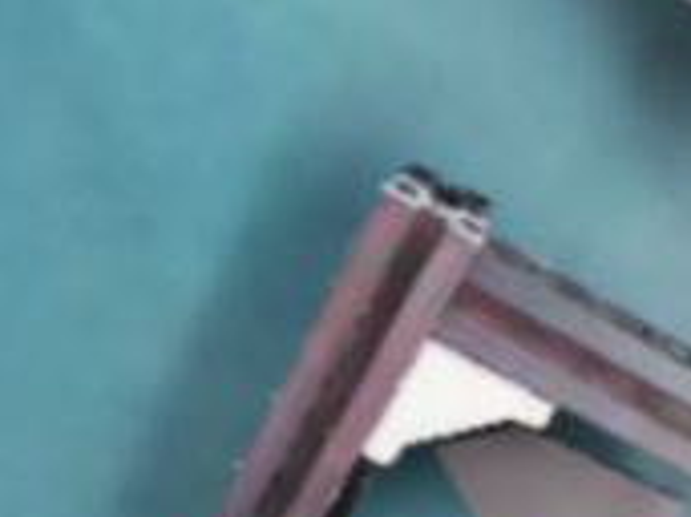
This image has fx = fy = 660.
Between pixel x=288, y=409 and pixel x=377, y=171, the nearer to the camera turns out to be pixel x=288, y=409.
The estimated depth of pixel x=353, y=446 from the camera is 13.2 cm.
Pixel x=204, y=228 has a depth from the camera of 18.1 cm.
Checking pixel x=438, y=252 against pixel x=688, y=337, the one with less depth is pixel x=438, y=252.
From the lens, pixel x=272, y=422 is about 13.5 cm away.
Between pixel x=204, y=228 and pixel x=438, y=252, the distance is 7.8 cm.
